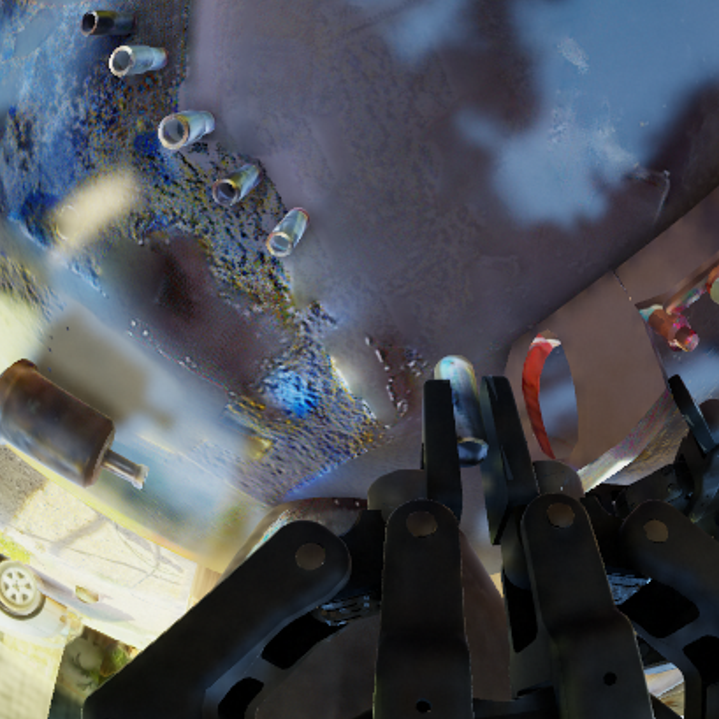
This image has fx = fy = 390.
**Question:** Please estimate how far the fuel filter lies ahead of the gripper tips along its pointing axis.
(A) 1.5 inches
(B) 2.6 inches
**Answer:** B

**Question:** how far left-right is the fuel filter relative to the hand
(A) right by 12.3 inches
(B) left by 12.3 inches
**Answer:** B

